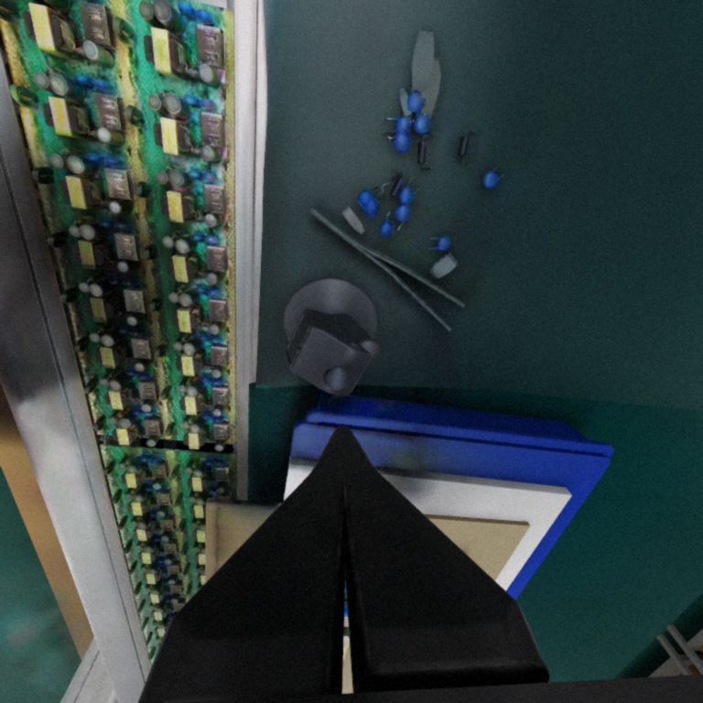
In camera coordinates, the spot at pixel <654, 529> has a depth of 30.7 cm.
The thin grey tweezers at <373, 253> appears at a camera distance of 17.0 cm.
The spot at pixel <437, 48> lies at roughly 14.4 cm from the camera.
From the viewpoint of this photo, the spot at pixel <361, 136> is 15.7 cm away.
